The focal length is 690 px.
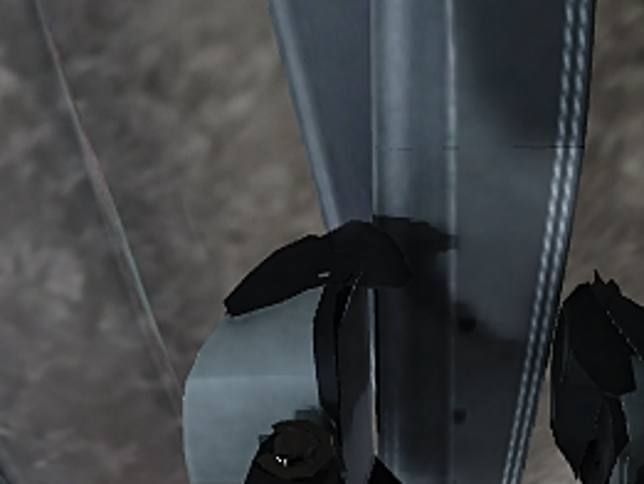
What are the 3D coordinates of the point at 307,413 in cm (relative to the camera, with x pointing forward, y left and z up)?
(8.3, 0.2, -2.1)

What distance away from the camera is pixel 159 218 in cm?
22.2

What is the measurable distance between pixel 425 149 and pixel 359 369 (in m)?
0.04

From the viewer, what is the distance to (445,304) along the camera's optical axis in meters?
0.12

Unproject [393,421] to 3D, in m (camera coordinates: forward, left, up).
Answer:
(0.142, -0.015, -0.038)

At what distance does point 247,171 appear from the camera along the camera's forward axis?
208mm

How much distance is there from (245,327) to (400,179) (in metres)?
0.04

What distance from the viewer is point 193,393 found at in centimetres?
8.3

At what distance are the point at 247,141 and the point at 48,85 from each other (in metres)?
0.07

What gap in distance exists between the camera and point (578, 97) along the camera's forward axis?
0.10 m

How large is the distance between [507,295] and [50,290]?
18.5 centimetres

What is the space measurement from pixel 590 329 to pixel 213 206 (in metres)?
0.14

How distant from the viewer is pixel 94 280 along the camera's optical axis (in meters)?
0.24

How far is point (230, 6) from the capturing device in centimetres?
17.8

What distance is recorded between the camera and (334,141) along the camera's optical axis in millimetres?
196

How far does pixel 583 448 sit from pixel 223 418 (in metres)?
0.06

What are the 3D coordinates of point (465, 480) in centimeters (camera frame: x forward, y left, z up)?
(15.2, -3.3, -5.6)

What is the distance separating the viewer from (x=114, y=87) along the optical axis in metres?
0.20
